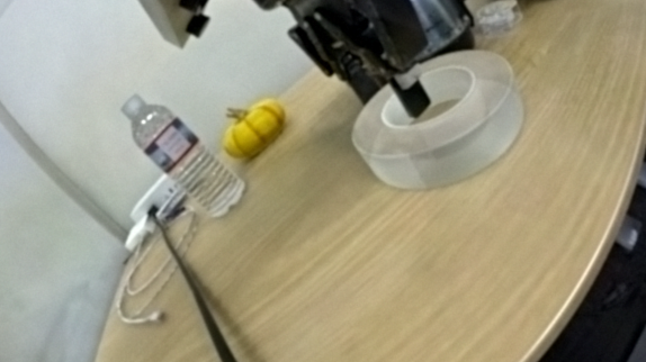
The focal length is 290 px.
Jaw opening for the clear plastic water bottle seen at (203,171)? ~5.9 centimeters.
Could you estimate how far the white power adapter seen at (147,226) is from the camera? ~59.8 centimeters.
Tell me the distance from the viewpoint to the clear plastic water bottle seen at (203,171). ~33.4 centimeters.
